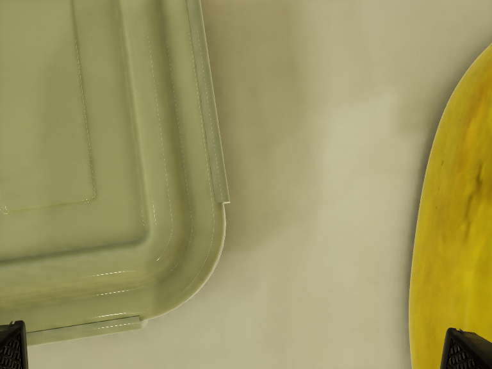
L/R of the spot at pixel (107, 350) w.r.t. gripper = left
range to the spot at pixel (8, 18) from gripper tips = 5 inches
the spot at pixel (417, 316) left/right of gripper = right
fingertips to the spot at pixel (107, 350) along approach axis = 3 inches
axial distance tip to the spot at pixel (417, 316) = 3 inches
